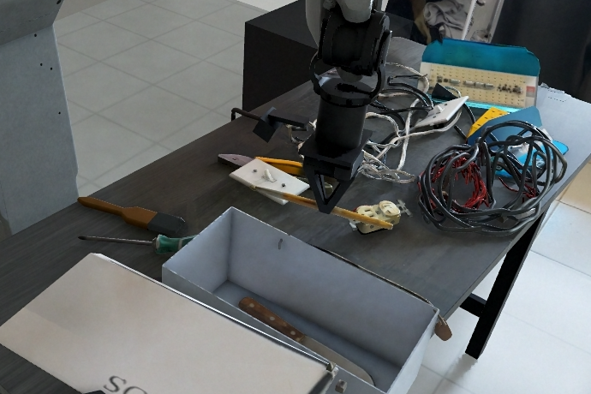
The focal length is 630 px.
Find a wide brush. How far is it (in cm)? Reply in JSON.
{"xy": [145, 223], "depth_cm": 94.4}
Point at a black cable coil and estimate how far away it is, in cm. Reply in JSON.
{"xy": [481, 145], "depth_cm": 106.7}
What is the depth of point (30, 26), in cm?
90.6
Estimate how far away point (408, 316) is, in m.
0.728
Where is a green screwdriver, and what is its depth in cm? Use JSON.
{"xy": [158, 246], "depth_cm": 89.5}
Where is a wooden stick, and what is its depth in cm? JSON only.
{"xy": [282, 194], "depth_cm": 84.3}
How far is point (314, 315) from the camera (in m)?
0.816
